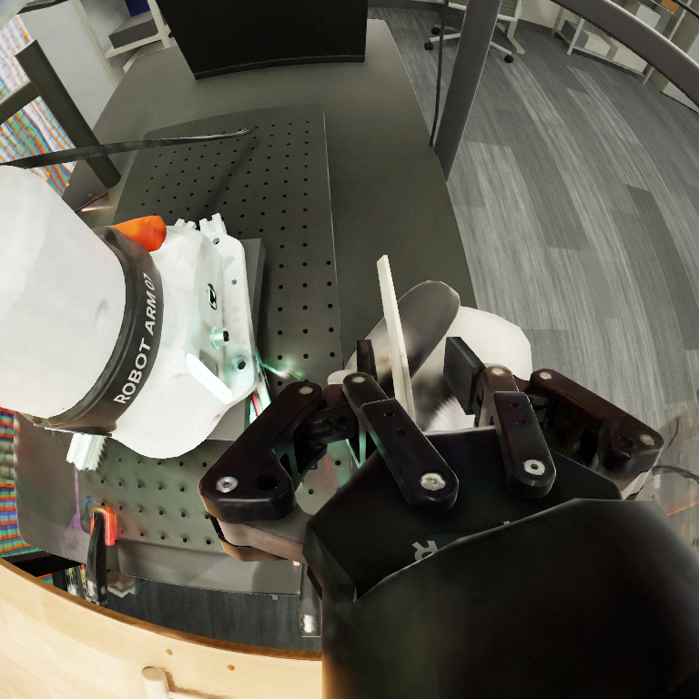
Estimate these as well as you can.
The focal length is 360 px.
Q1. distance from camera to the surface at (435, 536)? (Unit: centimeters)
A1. 6.5 centimeters

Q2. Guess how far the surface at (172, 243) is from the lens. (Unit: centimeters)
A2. 23.9 centimeters

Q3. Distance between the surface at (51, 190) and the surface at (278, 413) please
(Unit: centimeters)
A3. 14.2 centimeters

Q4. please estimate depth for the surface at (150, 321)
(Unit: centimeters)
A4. 17.9 centimeters

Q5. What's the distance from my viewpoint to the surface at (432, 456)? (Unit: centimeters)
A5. 7.9 centimeters

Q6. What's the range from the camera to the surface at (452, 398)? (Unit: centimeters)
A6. 18.9 centimeters

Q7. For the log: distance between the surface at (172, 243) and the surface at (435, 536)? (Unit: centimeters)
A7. 26.0 centimeters

